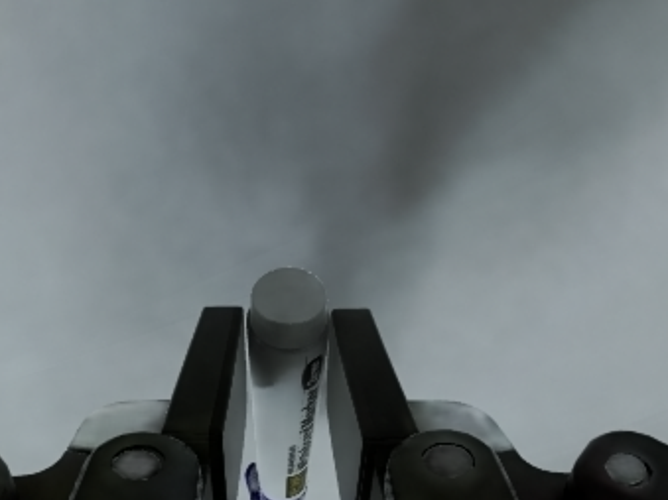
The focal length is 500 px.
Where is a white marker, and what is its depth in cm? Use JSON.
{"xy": [274, 310], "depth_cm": 7.7}
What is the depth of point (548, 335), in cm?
17.1
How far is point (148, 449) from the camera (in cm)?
4.5
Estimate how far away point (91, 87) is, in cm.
11.3
